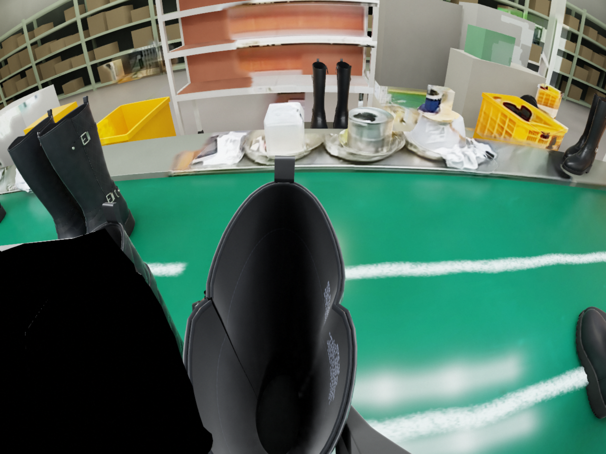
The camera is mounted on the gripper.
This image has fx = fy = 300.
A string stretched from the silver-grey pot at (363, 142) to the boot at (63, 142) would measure 74.8 cm.
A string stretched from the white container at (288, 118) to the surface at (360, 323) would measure 54.3 cm.
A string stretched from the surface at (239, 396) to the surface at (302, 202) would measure 12.5 cm.
